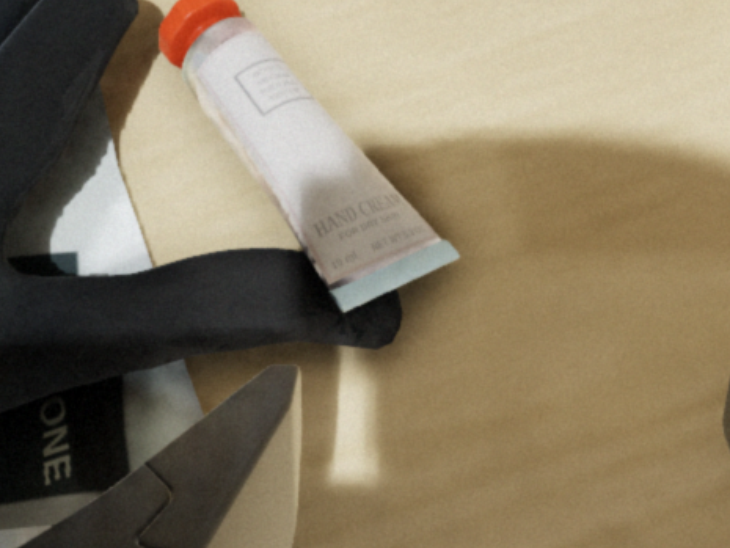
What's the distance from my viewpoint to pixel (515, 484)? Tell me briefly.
The photo places pixel (515, 484) at a depth of 167 millimetres.

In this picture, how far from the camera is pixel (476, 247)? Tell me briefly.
Pixel (476, 247) lies at roughly 186 millimetres from the camera.

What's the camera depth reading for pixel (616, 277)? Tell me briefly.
The depth of pixel (616, 277) is 183 millimetres.

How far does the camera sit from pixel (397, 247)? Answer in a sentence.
From where the picture was taken, pixel (397, 247) is about 174 millimetres away.

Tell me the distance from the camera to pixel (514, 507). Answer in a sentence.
From where the picture was taken, pixel (514, 507) is about 166 millimetres away.

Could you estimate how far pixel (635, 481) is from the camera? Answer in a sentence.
From where the picture was taken, pixel (635, 481) is about 168 millimetres away.

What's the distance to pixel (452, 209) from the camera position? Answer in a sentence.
From where the picture was taken, pixel (452, 209) is about 189 millimetres away.

